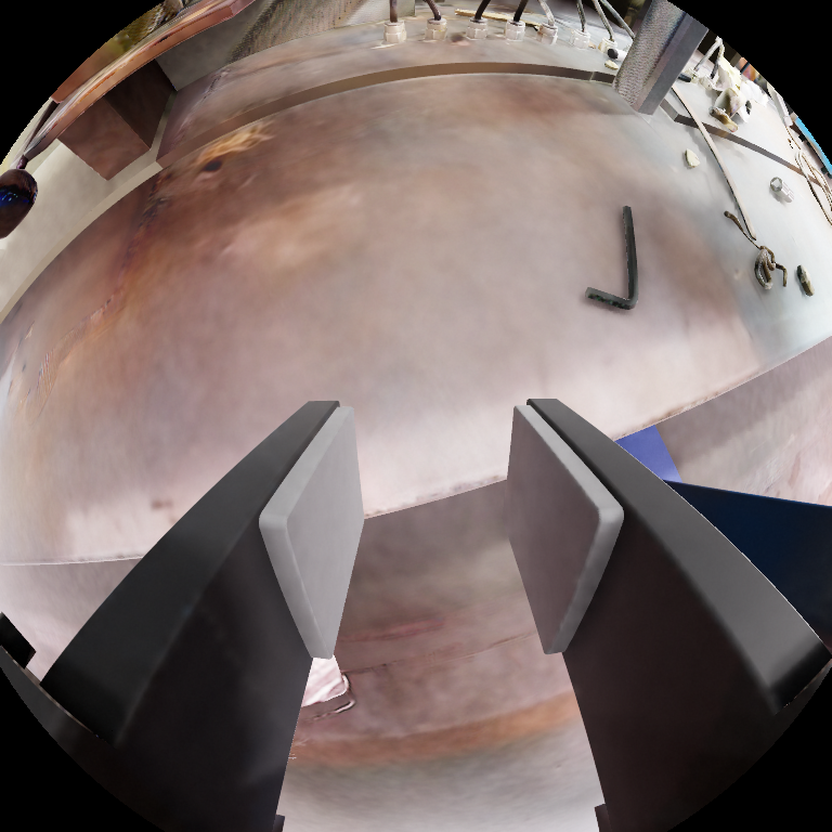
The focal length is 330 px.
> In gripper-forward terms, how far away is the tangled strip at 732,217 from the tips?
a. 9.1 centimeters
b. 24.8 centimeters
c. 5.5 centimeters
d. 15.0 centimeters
d.
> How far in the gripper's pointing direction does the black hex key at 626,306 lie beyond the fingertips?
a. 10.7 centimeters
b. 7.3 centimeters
a.
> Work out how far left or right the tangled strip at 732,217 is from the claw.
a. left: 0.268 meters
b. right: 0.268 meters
b.
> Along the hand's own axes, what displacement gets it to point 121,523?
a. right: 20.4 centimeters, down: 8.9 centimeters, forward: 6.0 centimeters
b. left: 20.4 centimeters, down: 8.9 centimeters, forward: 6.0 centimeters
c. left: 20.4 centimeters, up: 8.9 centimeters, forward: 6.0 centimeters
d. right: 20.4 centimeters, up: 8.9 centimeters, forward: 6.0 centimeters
b.
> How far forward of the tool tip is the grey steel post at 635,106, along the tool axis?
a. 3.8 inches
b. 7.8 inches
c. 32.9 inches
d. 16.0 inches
b.
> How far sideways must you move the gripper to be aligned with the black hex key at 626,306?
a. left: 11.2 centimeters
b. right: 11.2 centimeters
b.
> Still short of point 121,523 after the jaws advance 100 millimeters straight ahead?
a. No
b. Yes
a.
